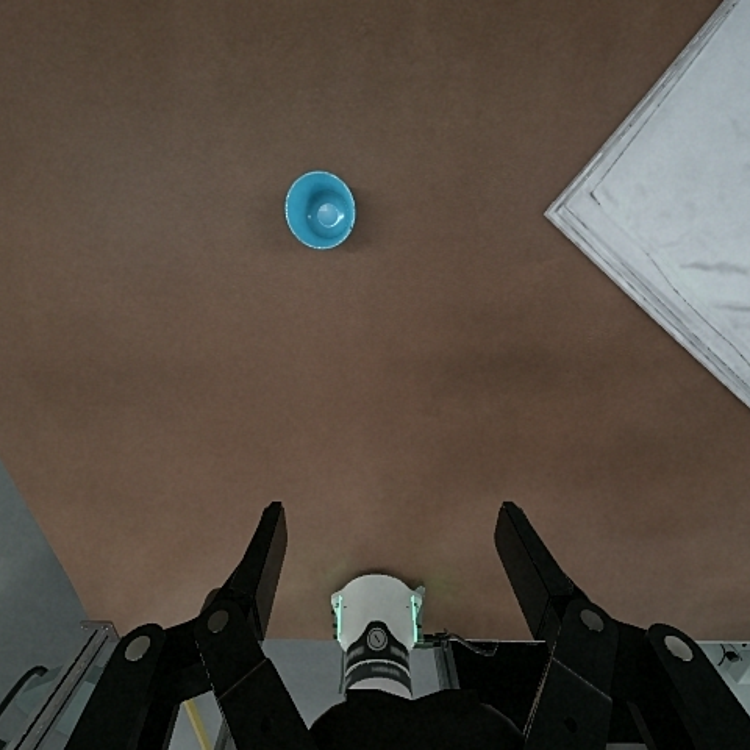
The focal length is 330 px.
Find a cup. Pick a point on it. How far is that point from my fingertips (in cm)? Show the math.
Where the fingertips would meet: at (389, 498), depth: about 14.9 cm
Cup: at (308, 217), depth: about 42.6 cm
Forward = object depth - fingertip depth = 42.6 - 14.9 = 27.7 cm
Right of the fingertips: about -8.2 cm
Down from the fingertips: about -25.6 cm
Straight-line distance = sqrt(forward^2 + right^2 + down^2) = sqrt(27.7^2 + (-8.2)^2 + (-25.6)^2) = 38.6 cm
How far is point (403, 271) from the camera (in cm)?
45.7
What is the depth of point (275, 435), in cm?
56.4
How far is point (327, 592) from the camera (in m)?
0.722
